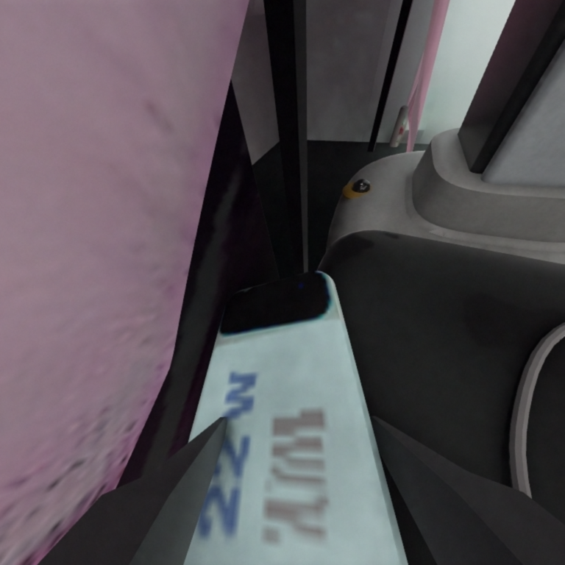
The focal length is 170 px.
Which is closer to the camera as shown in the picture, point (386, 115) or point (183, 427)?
point (183, 427)

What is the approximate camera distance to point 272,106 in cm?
117.6

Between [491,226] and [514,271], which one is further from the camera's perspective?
[491,226]

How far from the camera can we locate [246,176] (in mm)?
93

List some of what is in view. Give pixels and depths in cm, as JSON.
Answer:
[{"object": "cable", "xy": [532, 363], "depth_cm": 6.9}]

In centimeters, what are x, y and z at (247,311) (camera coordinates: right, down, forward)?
(-1.9, 1.6, 9.6)

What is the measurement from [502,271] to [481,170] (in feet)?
0.879

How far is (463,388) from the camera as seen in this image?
70mm

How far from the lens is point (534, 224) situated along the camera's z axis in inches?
9.32

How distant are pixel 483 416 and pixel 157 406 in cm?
14.3

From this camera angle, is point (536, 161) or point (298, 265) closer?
point (536, 161)

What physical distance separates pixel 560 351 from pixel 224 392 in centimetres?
14.3

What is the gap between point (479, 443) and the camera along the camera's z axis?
61 mm

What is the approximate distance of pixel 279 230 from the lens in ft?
2.520

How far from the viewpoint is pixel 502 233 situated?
0.258 metres

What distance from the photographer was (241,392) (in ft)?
0.227

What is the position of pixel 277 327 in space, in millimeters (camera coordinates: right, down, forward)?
(-2, 21, 82)

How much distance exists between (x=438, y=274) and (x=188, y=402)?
0.172m
